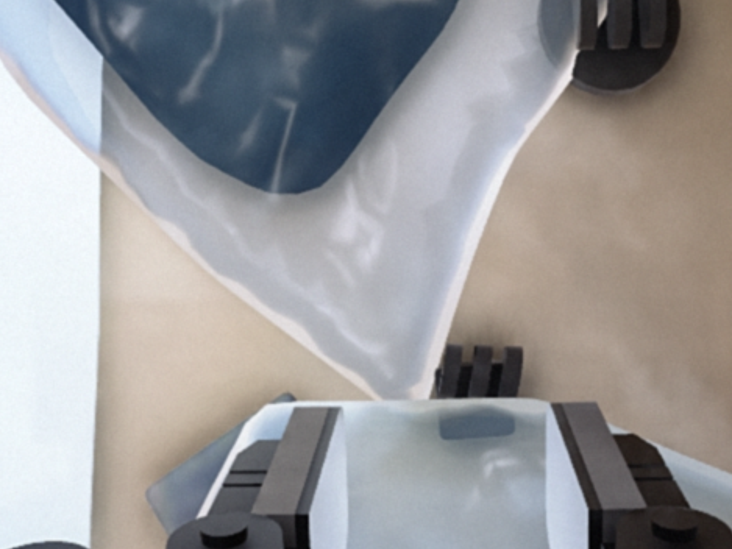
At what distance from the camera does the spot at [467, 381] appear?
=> 19.4 cm
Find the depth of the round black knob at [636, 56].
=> 18.9 cm
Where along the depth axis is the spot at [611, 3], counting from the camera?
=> 18.3 cm
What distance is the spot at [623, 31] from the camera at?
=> 18.2 cm
